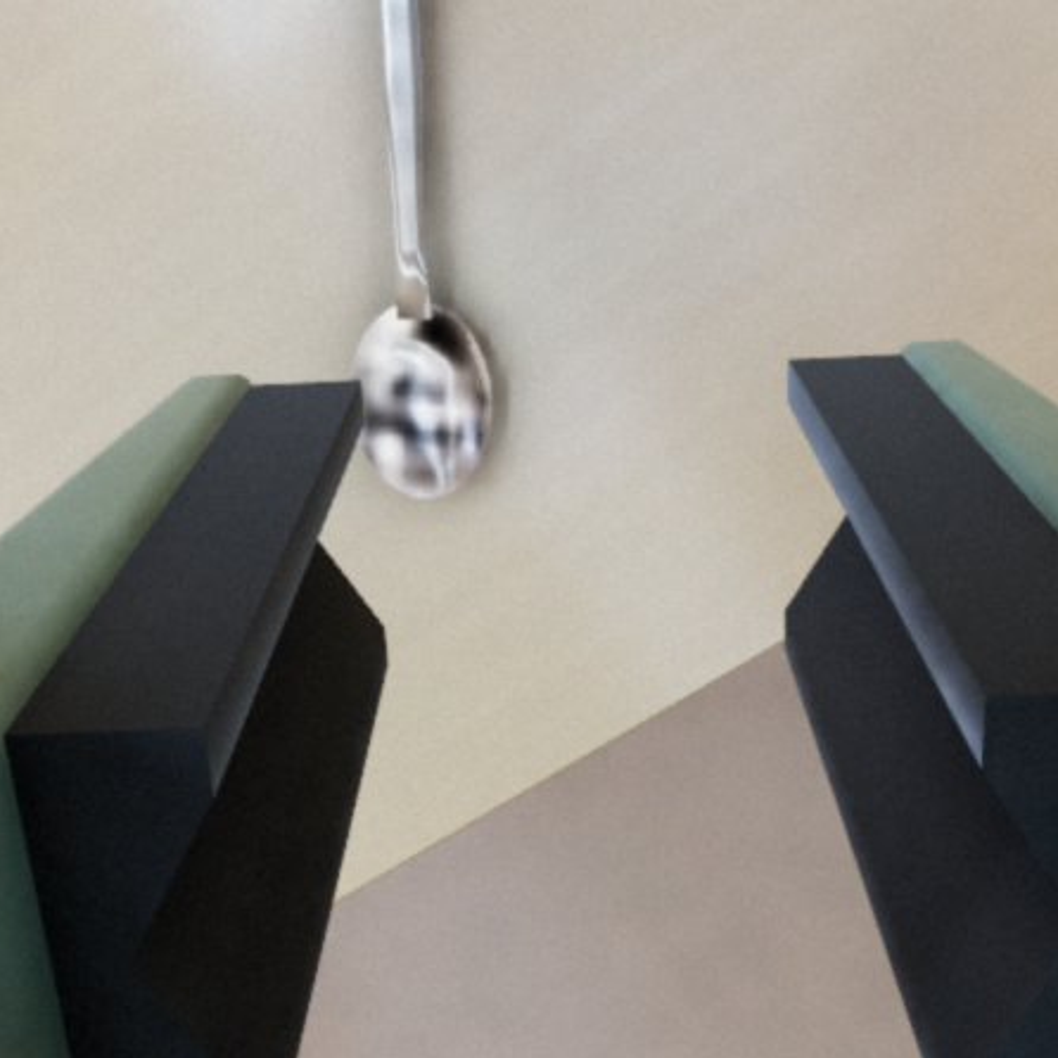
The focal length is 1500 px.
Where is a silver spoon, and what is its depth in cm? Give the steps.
Location: (416, 375)
Opposite edges: (379, 19), (434, 497)
Span in the image = sqrt((434 - 379)^2 + (497 - 19)^2) = 481 px
Actual span ≈ 8.9 cm
Distance = focal length * actual span / span in the image = 1500 * 8.9 / 481 = 27.8 cm
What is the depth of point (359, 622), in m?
0.104
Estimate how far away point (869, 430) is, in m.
0.085
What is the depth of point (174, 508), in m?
0.078
